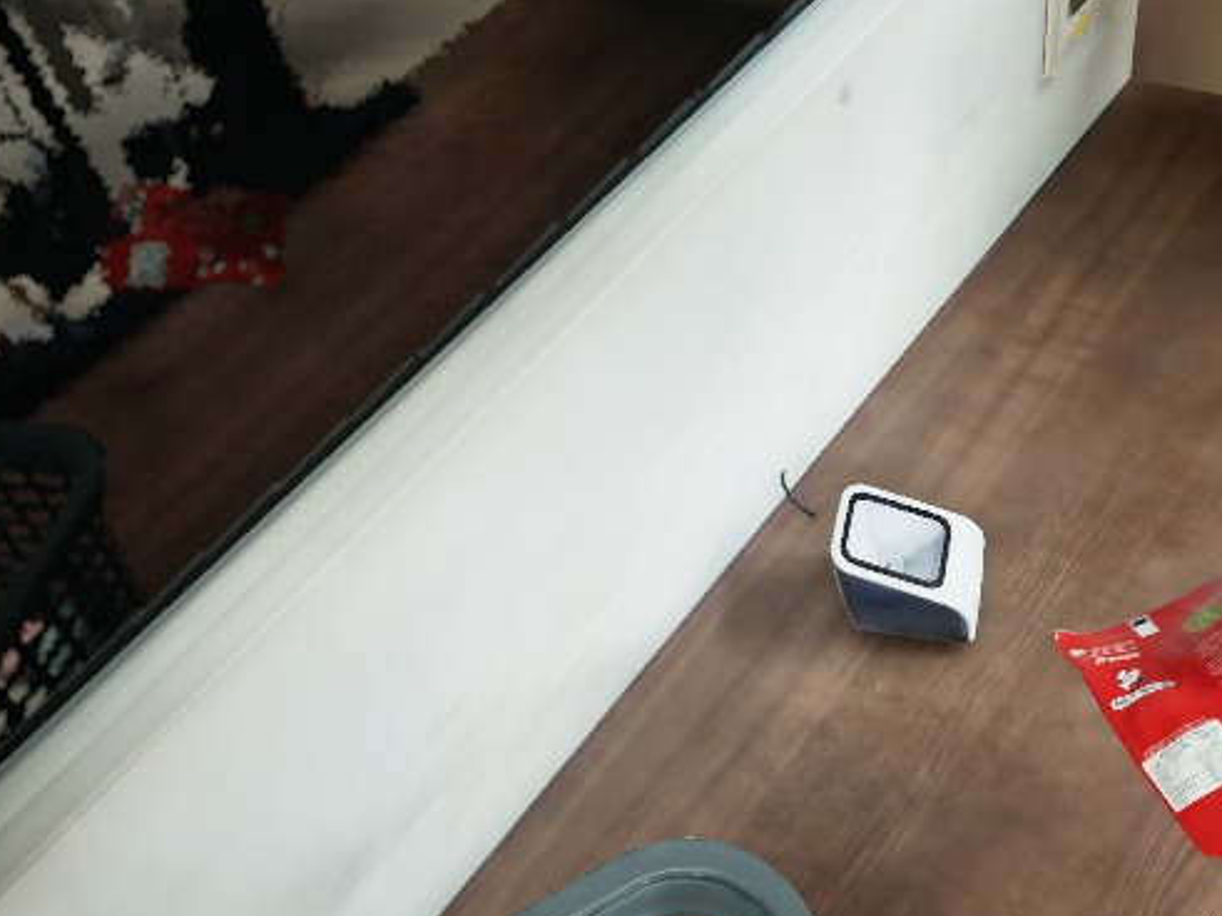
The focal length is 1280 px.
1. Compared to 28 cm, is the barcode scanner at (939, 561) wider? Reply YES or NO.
NO
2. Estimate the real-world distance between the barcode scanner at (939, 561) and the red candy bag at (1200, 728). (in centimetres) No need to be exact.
Approx. 35 cm
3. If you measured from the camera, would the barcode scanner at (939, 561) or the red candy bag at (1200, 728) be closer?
The red candy bag
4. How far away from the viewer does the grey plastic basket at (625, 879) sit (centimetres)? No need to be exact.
Approx. 64 cm
